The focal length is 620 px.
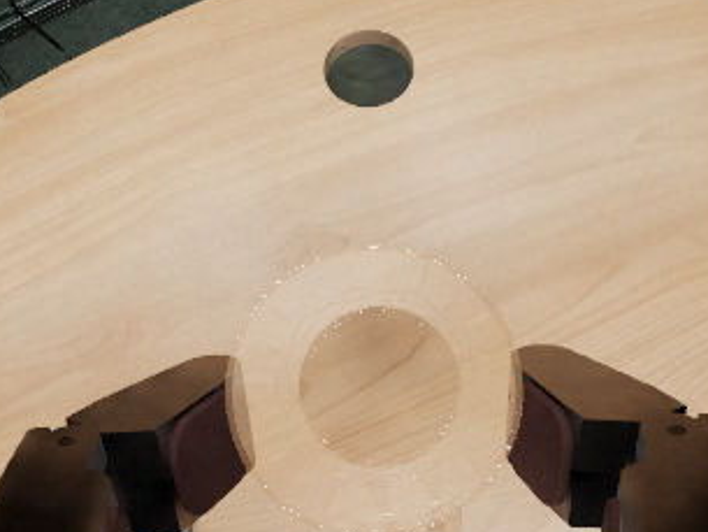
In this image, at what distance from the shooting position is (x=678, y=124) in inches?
12.57

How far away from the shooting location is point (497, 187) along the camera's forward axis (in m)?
0.318

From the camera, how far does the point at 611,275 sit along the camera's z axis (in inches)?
12.08

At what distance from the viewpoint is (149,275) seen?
12.67 inches

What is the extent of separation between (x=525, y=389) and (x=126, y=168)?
26.3 centimetres

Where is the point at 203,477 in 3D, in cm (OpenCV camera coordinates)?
(-4.1, 5.5, 15.5)

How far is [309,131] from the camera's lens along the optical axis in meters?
0.330

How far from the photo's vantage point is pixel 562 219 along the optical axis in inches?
12.34

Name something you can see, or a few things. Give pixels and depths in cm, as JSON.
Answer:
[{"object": "clear cup", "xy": [430, 396], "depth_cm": 24.6}]

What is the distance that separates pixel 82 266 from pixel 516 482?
26.1cm

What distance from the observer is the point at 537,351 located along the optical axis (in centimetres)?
17.4

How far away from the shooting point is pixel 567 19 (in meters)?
0.334

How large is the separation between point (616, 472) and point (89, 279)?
286mm

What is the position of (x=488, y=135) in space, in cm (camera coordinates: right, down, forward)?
(7.1, -7.1, 32.4)
